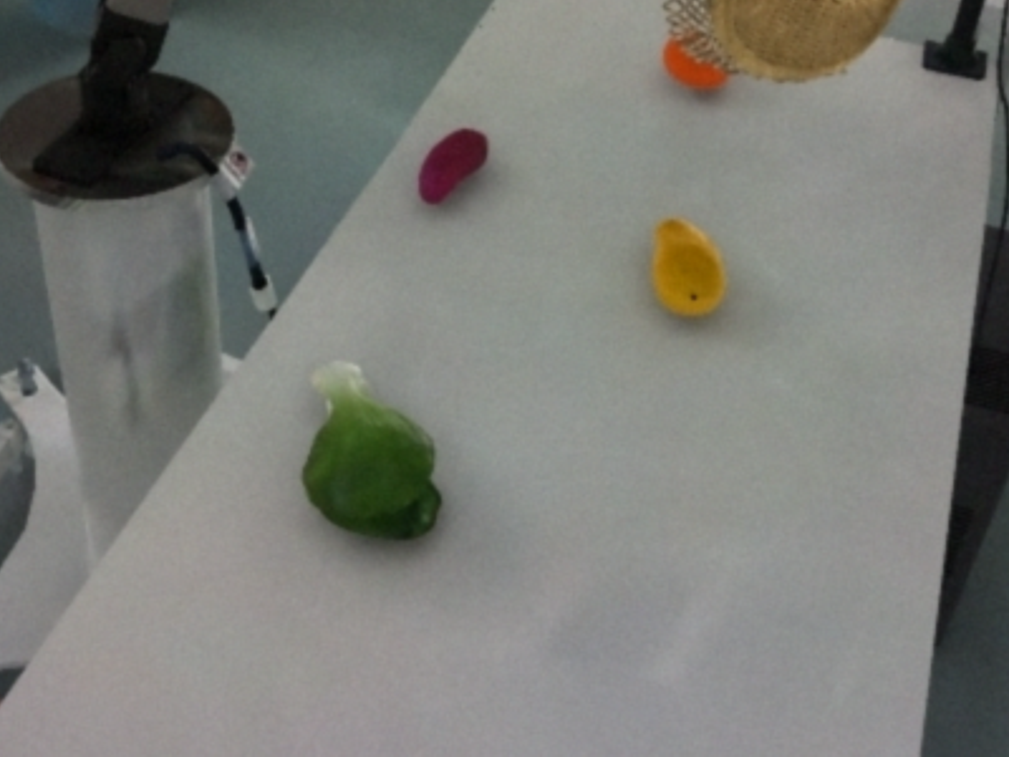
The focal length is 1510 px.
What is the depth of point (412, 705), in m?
1.04
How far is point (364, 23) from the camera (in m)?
3.23
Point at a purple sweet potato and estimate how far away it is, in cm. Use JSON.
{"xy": [465, 150], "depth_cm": 150.9}
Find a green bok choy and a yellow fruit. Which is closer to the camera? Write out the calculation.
Green bok choy: at (356, 488), depth ≈ 111.2 cm
Yellow fruit: at (692, 283), depth ≈ 135.4 cm
Depths: 111.2 < 135.4
Closer: green bok choy
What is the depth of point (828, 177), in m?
1.59
